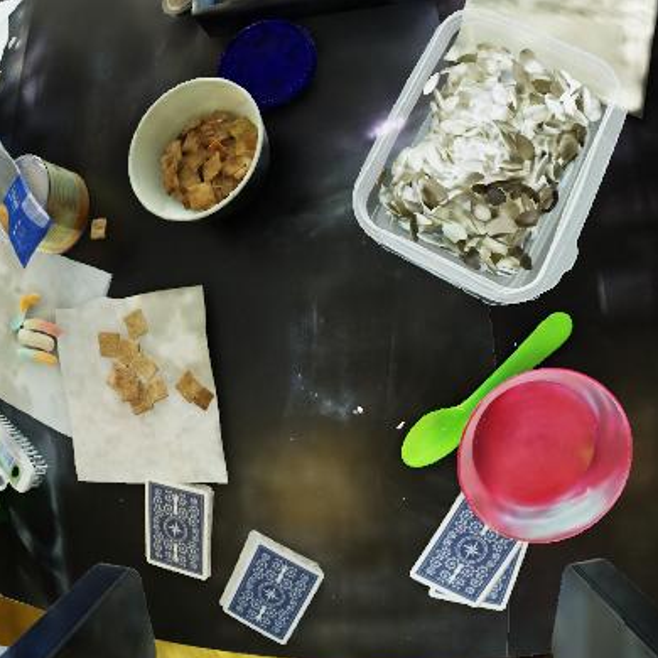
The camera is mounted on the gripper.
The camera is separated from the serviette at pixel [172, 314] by 41.2cm.
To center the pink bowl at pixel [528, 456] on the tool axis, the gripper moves 13.4cm right and 4.5cm down.
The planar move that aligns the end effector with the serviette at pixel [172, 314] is 14.6cm left and 6.2cm up.
